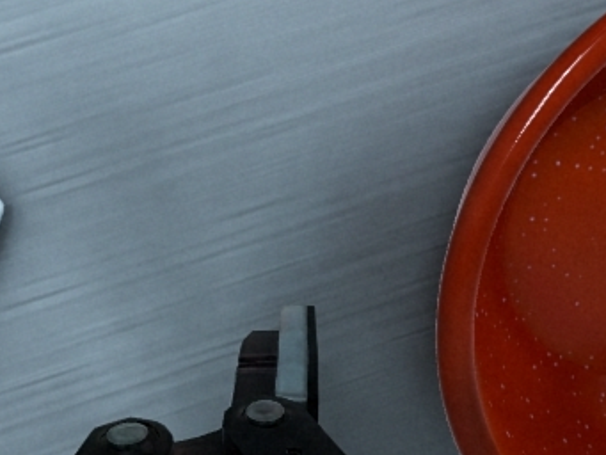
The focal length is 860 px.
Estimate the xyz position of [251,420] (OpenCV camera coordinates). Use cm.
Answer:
(-0.7, 2.6, 11.6)

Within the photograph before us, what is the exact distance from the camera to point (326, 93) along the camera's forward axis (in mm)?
227

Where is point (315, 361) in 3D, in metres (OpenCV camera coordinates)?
(0.002, 0.021, 0.137)

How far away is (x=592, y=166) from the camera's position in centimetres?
24.0

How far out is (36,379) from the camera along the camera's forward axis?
0.776 feet

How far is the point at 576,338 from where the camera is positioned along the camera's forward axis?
257 mm

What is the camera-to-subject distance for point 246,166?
0.751 ft

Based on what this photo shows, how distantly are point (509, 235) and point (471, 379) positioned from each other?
6.4 cm

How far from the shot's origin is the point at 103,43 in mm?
212

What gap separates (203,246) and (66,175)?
0.04 m

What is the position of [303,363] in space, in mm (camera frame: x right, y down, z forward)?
(0, 21, 136)

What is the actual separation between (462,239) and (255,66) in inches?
2.98

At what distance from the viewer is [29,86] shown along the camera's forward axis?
0.694 ft

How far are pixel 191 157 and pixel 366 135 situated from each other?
0.05 metres

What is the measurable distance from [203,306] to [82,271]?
0.114ft

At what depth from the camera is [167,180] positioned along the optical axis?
22.6 cm

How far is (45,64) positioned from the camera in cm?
21.1
